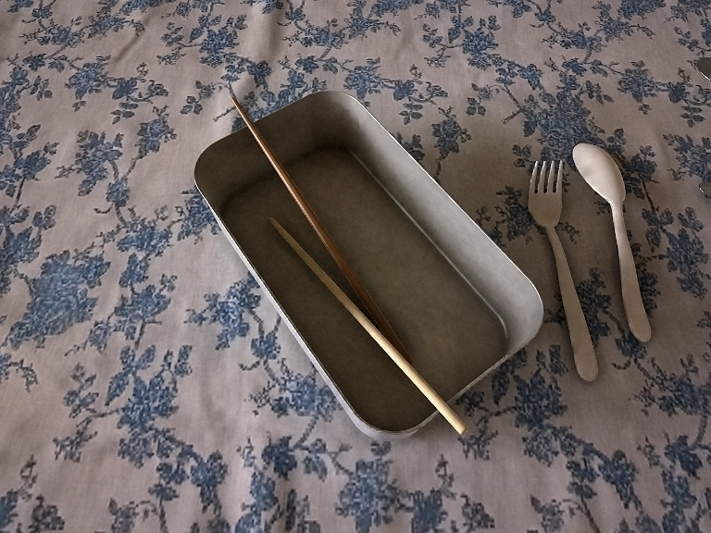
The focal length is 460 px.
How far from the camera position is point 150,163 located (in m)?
0.362

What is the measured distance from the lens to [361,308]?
1.021 feet

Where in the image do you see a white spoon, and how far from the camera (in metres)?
(592,166), 0.346 metres

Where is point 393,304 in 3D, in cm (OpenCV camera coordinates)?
(2.6, 2.6, 31.3)

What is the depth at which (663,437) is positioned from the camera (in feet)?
0.917

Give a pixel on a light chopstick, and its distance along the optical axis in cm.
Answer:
(460, 424), 21.7 cm

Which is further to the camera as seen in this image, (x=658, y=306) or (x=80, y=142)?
(x=80, y=142)

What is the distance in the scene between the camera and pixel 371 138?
32.7 centimetres

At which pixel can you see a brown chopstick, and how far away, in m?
(375, 314), 0.291 m

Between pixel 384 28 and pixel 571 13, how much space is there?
0.184 m

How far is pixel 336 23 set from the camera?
0.434m

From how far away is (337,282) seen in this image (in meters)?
0.319

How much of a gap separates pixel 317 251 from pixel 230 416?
124 millimetres

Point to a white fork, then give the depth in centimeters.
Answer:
[546, 206], 34.5 centimeters

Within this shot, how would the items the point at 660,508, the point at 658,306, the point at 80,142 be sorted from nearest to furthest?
the point at 660,508 < the point at 658,306 < the point at 80,142

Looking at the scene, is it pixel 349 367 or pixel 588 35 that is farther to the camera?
pixel 588 35

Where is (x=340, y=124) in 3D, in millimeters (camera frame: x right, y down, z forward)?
(-12, -107, 346)

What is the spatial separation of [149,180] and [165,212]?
32 mm

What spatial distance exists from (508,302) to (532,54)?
26.2 cm

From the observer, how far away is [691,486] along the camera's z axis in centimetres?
26.8

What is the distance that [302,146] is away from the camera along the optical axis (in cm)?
35.6
